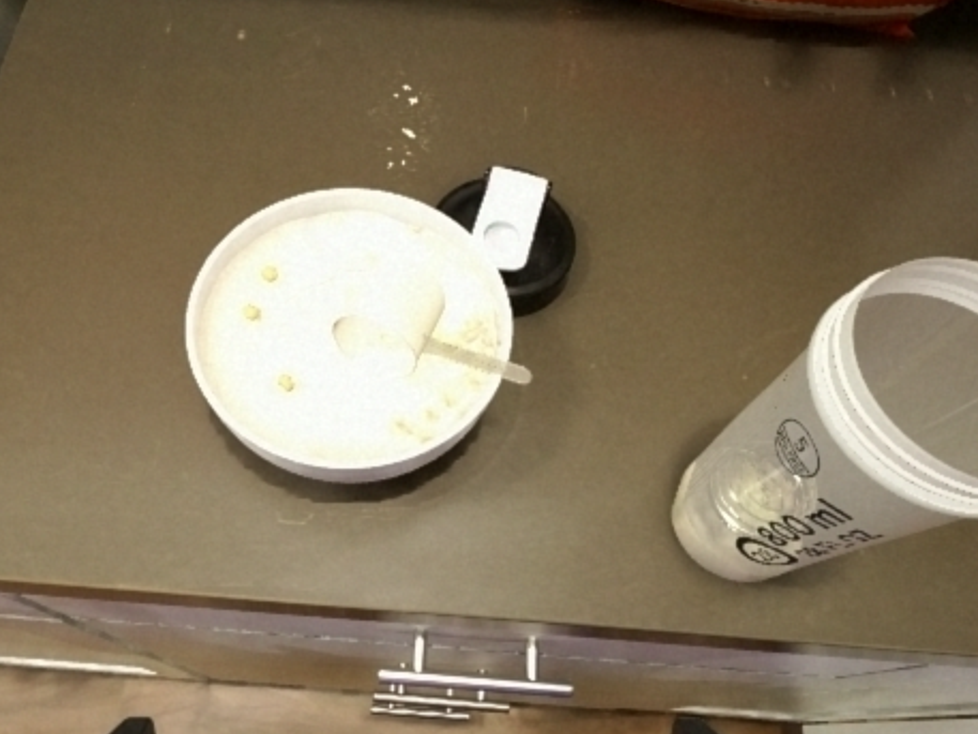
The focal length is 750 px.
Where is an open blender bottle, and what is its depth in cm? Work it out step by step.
Location: (910, 349)
Opposite edges: (845, 293), (907, 534)
Apparent size = √((907 - 845)² + (534 - 293)²) = 249 px
Physical size ≈ 9.4 cm
Depth = focal length · physical size / apparent size = 750 · 9.4 / 249 = 28.3 cm
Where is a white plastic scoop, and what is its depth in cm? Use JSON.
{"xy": [396, 287], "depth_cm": 36.8}
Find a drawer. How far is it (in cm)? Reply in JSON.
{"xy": [195, 640], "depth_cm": 66.1}
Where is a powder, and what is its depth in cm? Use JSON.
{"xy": [356, 240], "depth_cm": 41.7}
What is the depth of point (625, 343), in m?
0.462
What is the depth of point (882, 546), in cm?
41.7
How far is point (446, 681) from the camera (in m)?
0.489
